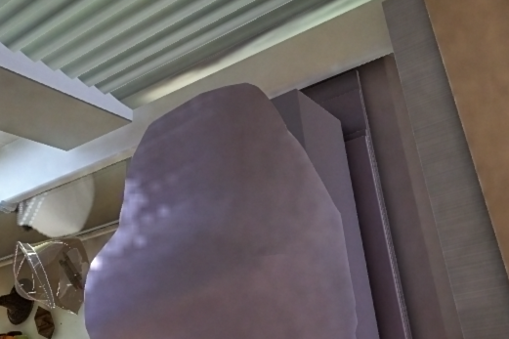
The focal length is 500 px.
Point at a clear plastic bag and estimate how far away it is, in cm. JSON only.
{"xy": [64, 260], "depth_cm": 91.6}
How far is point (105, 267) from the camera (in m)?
0.281
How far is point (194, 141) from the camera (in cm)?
30.9
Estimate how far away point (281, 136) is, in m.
0.298
